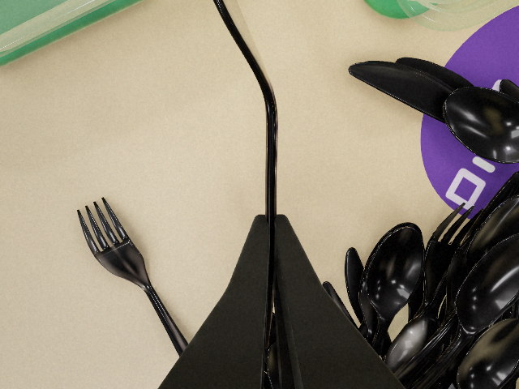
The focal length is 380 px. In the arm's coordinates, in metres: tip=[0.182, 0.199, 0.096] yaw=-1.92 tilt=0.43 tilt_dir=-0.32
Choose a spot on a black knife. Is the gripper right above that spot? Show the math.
Black knife: at (396, 78)
Spot straight below the gripper: (267, 147)
Offset right in the image: about 0.063 m
Offset up in the image: about 0.036 m
Image right, in the arm's axes = (cos(yaw), sin(yaw)) = (cos(-1.92), sin(-1.92)) = (-0.342, -0.940)
Image up, in the arm's axes = (-sin(yaw), cos(yaw)) = (0.940, -0.342)
Move = offset right * image right + offset up * image up = 0.063 * (-0.342, -0.940) + 0.036 * (0.940, -0.342) = (0.012, -0.072) m
New position = tip + move = (0.182, 0.199) + (0.012, -0.072) = (0.194, 0.127) m
Length of the move = sqrt(0.012^2 + (-0.072)^2) = 0.073 m
Lined up (within 0.02 m)? 0.073 >= 0.02, so no
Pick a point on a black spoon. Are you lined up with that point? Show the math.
Black spoon: at (473, 127)
Spot straight below the gripper: (267, 147)
Offset right in the image: about 0.103 m
Offset up in the image: about 0.013 m
Image right, in the arm's axes = (cos(yaw), sin(yaw)) = (cos(-1.92), sin(-1.92)) = (-0.342, -0.940)
Image up, in the arm's axes = (-sin(yaw), cos(yaw)) = (0.940, -0.342)
Move = offset right * image right + offset up * image up = 0.103 * (-0.342, -0.940) + 0.013 * (0.940, -0.342) = (-0.023, -0.101) m
New position = tip + move = (0.182, 0.199) + (-0.023, -0.101) = (0.159, 0.098) m
Length of the move = sqrt((-0.023)^2 + (-0.101)^2) = 0.104 m
Lined up (within 0.02 m)? 0.104 >= 0.02, so no
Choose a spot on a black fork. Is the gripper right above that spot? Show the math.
Black fork: at (119, 259)
Spot straight below the gripper: (267, 147)
Offset right in the image: about -0.084 m
Offset up in the image: about -0.064 m
Image right, in the arm's axes = (cos(yaw), sin(yaw)) = (cos(-1.92), sin(-1.92)) = (-0.342, -0.940)
Image up, in the arm's axes = (-sin(yaw), cos(yaw)) = (0.940, -0.342)
Move = offset right * image right + offset up * image up = -0.084 * (-0.342, -0.940) + (-0.064) * (0.940, -0.342) = (-0.031, 0.101) m
New position = tip + move = (0.182, 0.199) + (-0.031, 0.101) = (0.151, 0.300) m
Length of the move = sqrt((-0.031)^2 + 0.101^2) = 0.106 m
Lined up (within 0.02 m)? 0.106 >= 0.02, so no
